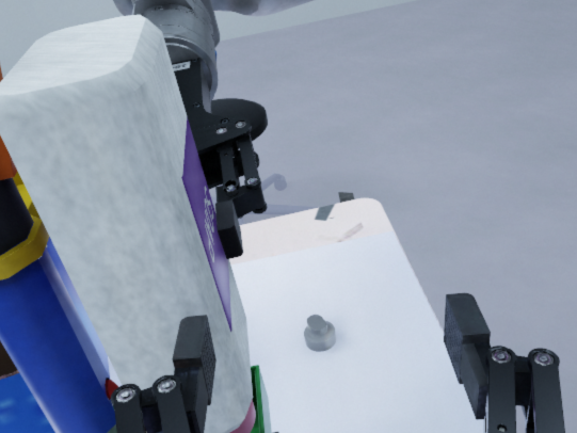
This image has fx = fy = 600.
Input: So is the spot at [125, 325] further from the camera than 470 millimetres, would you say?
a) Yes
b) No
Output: b)
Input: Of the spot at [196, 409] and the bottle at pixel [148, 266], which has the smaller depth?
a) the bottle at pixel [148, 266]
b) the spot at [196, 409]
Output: b)
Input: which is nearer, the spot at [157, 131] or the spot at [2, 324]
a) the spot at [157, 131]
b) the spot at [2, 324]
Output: a)
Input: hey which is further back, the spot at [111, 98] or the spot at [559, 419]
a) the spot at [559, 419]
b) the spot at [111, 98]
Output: b)
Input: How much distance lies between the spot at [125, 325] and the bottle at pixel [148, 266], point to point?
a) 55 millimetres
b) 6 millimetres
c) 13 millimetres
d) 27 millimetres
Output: d)
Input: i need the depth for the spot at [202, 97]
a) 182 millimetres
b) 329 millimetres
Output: b)
